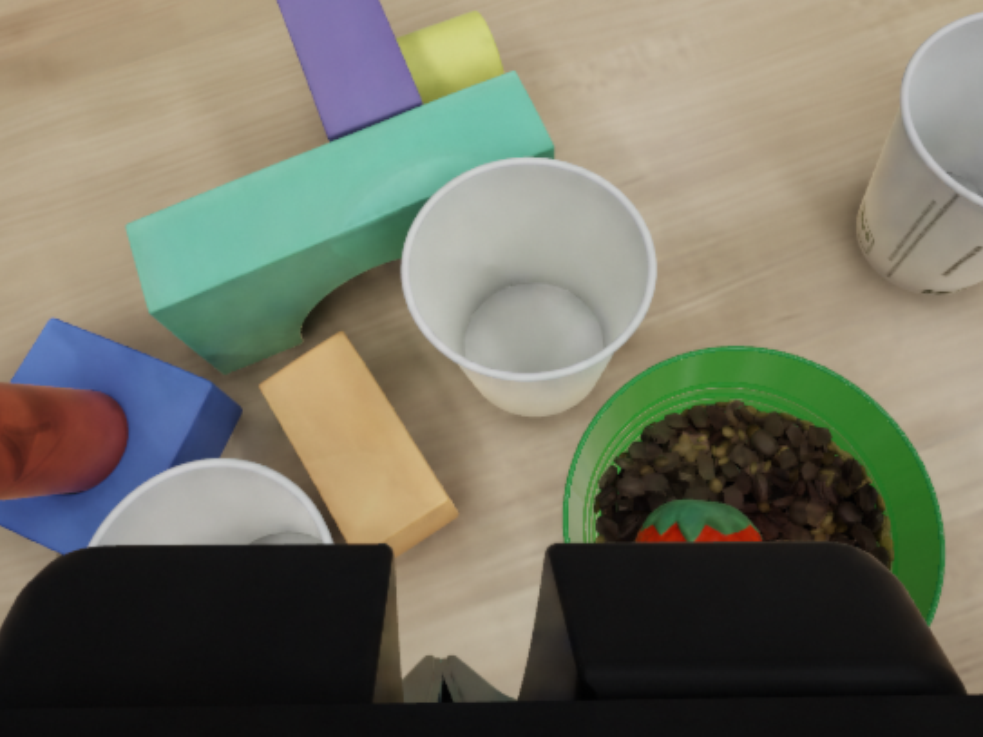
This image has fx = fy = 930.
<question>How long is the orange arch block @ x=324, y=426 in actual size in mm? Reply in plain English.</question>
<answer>About 82 millimeters, I think.</answer>
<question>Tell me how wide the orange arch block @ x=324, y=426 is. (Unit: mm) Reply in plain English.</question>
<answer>Around 37 millimeters across.</answer>
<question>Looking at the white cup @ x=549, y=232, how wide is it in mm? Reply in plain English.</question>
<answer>80 millimeters, roughly.</answer>
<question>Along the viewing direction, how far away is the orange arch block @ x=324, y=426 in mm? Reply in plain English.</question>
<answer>The orange arch block @ x=324, y=426 sits about 334 millimeters away.</answer>
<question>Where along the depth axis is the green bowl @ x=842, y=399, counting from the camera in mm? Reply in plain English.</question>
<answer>Depth: 319 millimeters.</answer>
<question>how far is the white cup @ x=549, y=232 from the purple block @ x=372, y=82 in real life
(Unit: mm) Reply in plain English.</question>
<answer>Somewhere around 85 millimeters.</answer>
